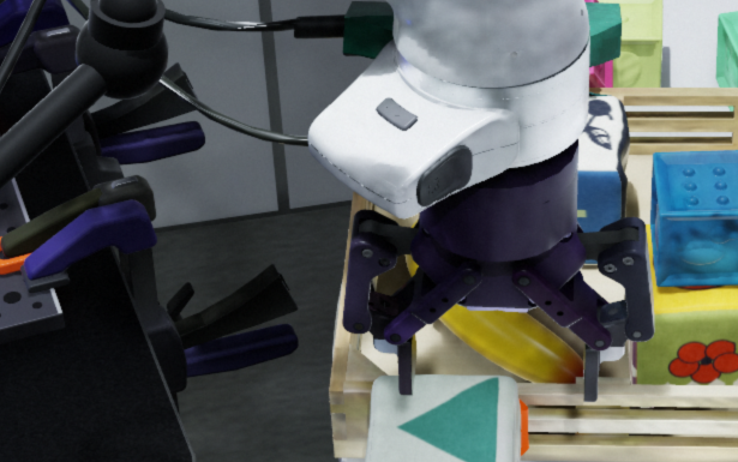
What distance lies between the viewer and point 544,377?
1.38 meters

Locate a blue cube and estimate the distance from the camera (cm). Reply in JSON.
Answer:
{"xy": [700, 221], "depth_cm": 130.2}

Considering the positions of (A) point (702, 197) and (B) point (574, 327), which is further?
(A) point (702, 197)

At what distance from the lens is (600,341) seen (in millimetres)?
1168

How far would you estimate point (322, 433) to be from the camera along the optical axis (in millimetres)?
2416

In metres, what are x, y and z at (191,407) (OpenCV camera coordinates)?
(-0.182, 0.181, 2.454)

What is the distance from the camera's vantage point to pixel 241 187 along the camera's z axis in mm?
2644

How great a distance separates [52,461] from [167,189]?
129.8 centimetres

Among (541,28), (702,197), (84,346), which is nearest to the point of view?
(541,28)

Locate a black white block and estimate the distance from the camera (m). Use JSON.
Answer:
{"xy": [420, 448], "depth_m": 1.256}

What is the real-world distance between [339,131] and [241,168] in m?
1.57

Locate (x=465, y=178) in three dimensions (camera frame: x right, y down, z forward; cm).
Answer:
(4.2, -2.3, 105.3)

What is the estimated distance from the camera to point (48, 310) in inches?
56.03

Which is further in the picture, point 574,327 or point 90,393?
point 90,393

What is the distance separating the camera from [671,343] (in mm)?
1334

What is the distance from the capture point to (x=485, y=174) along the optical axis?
3.477 feet

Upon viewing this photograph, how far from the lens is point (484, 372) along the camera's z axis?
4.610ft

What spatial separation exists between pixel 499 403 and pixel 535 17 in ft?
1.02

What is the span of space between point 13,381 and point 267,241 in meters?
1.26
